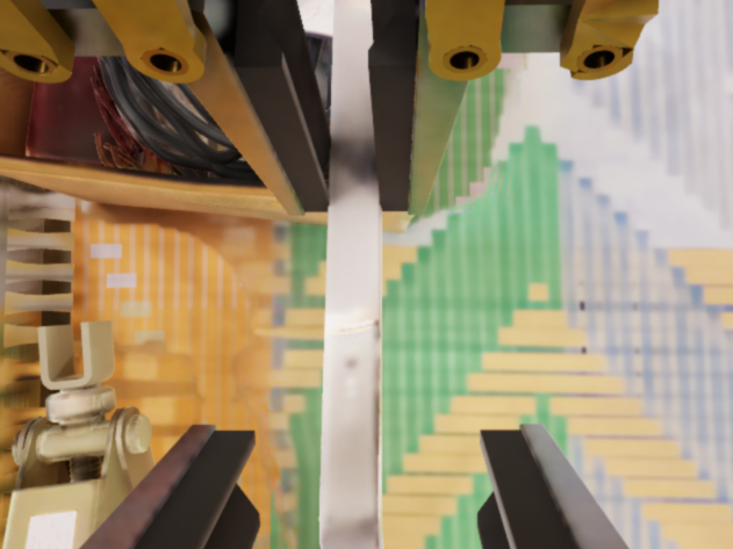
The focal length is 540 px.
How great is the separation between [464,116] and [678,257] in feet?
0.464

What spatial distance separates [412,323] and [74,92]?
0.192 metres

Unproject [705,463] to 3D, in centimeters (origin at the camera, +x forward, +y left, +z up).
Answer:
(27.8, -18.1, -10.1)

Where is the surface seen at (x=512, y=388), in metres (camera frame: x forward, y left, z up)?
(0.288, -0.080, -0.062)

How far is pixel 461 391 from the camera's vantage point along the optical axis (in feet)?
0.950

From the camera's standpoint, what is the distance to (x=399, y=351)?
0.962 ft

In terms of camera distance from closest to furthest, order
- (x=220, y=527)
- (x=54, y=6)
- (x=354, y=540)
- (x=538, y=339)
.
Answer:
(x=54, y=6)
(x=220, y=527)
(x=354, y=540)
(x=538, y=339)

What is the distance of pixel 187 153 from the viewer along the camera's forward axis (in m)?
0.220

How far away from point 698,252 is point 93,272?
33.2cm

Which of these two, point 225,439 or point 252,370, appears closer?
point 225,439

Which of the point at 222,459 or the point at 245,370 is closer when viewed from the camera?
the point at 222,459

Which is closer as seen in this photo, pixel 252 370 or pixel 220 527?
pixel 220 527

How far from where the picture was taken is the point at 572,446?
0.930ft

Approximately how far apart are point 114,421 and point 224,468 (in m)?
0.148

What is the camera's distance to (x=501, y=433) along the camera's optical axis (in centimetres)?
9.7

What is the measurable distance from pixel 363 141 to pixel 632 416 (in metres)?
0.227

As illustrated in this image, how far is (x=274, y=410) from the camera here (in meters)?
0.295

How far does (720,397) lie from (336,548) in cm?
25.0

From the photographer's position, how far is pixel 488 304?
29.1cm

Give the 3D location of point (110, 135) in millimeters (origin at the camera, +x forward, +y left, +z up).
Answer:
(237, 110, 60)

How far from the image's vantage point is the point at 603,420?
11.13 inches

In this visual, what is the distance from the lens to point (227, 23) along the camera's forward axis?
81mm

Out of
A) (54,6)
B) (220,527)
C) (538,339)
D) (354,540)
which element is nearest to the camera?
(54,6)
